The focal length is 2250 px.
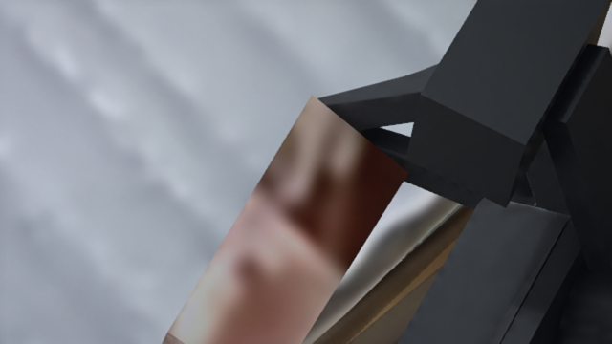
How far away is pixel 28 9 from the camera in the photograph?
0.683 m

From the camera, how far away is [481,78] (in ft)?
1.391

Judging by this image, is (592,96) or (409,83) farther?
(409,83)

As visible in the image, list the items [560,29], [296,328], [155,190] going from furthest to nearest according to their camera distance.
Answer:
1. [155,190]
2. [296,328]
3. [560,29]

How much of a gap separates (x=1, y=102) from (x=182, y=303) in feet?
0.269

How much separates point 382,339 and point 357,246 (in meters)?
0.159

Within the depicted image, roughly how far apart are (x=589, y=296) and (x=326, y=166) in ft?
0.320

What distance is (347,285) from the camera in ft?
2.176

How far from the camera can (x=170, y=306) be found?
65.1cm

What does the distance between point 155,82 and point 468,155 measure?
0.259m

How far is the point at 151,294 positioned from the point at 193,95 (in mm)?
64

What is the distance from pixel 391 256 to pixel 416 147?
234mm

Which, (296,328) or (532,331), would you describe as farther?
(296,328)

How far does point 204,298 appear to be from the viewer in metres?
0.530

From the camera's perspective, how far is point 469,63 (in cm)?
42.5

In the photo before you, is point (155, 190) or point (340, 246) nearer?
point (340, 246)

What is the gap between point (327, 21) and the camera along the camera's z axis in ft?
2.261

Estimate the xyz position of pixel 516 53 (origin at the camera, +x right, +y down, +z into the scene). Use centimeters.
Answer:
(4.0, -2.3, 42.7)

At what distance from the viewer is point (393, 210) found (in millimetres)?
672

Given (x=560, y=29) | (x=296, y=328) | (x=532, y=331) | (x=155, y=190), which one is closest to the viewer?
(x=560, y=29)

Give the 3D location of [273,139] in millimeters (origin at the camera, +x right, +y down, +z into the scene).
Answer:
(-10, -10, 673)

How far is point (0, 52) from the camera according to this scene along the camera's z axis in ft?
2.217

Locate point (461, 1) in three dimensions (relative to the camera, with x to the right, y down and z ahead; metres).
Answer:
(0.048, -0.053, 0.697)
